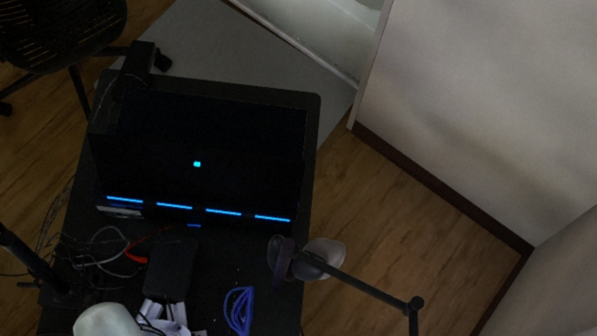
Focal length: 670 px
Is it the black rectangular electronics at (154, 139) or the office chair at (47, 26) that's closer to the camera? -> The black rectangular electronics
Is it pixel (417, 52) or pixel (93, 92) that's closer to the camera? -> Pixel (417, 52)
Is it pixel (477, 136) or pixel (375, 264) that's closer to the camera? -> Pixel (477, 136)
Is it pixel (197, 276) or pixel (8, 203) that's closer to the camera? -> Pixel (197, 276)
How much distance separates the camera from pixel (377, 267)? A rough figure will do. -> 2.4 meters
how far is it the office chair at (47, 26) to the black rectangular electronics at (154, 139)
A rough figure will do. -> 0.8 meters
